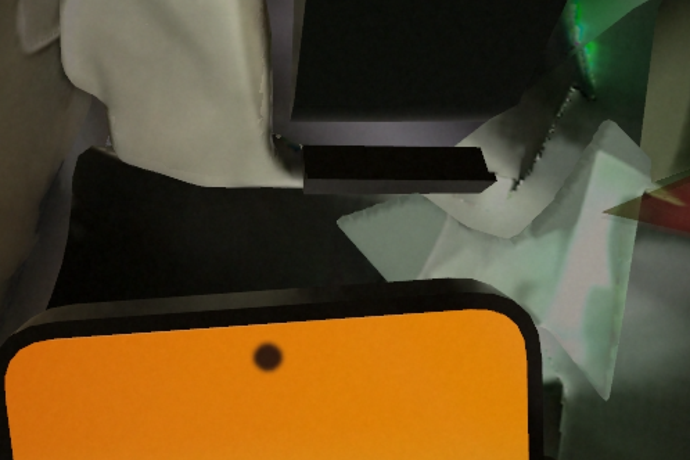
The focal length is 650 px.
Tool tip moves 11 cm along its heading. Still short of the pale green paper at (x=567, y=236) afterwards?

nope

Align with the pale green paper at (x=567, y=236): left or right?

right

